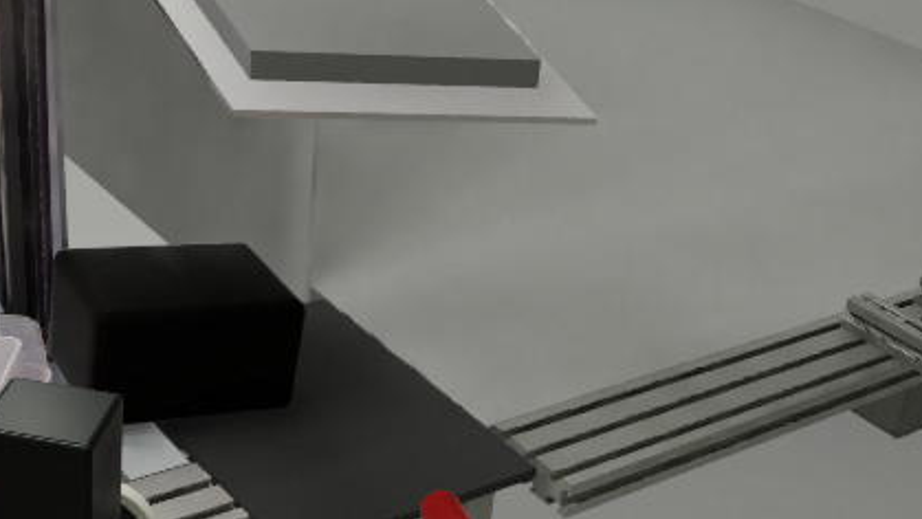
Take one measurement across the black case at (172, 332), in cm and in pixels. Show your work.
Actual span: about 18.5 cm
Edge pixels: (48, 337), (303, 328)
Apparent span = sqrt((303 - 48)^2 + (337 - 328)^2) = 255 px
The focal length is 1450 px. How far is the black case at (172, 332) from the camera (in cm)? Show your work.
Depth = focal length * actual span / apparent span = 1450 * 18.5 / 255 = 105.2 cm
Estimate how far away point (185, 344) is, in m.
0.990
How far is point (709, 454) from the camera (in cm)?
111.9
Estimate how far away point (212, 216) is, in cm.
134.7
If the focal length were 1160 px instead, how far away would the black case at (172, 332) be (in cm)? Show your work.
Depth = focal length * actual span / apparent span = 1160 * 18.5 / 255 = 84.2 cm
